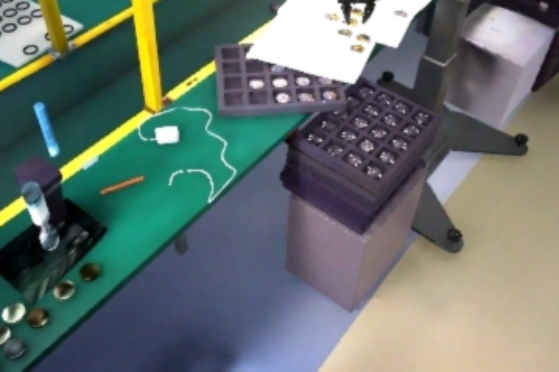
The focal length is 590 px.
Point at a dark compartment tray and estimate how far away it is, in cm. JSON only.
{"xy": [363, 193], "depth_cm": 186.2}
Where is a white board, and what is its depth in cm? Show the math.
Pixel: (288, 45)
Edges: (271, 22), (373, 47)
Size in the image = √((373 - 271)² + (47 - 22)²) = 105 px
Physical size ≈ 38.4 cm
Depth = focal length × physical size / size in the image = 590 × 38.4 / 105 = 215.8 cm
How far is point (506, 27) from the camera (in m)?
2.995
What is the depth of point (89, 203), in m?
1.637
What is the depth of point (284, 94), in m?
1.947
